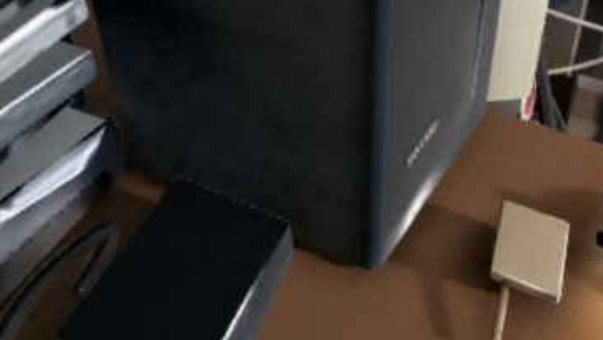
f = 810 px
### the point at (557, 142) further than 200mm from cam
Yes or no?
Yes.

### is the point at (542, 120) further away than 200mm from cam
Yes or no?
Yes.

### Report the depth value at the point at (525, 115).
465mm.

